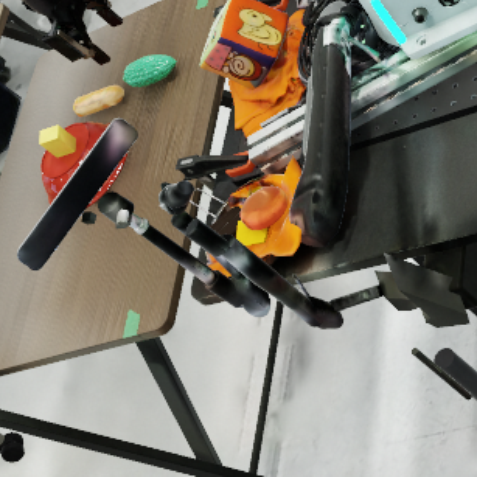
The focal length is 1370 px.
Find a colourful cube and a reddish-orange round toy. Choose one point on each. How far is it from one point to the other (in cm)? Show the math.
Colourful cube: at (246, 53), depth: about 170.9 cm
Reddish-orange round toy: at (255, 208), depth: about 157.7 cm
Difference in the image plane: about 18.3 cm
Depth difference = 170.9 - 157.7 = 13.2 cm
Distance = sqrt(difference in the image plane^2 + depth difference^2) = sqrt(18.3^2 + 13.2^2) = 22.6 cm
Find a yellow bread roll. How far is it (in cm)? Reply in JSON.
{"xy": [103, 100], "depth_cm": 208.7}
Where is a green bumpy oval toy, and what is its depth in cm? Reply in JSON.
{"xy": [146, 69], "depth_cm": 202.0}
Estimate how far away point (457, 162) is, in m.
1.479
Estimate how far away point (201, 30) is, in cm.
205.2
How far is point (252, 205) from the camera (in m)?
1.585
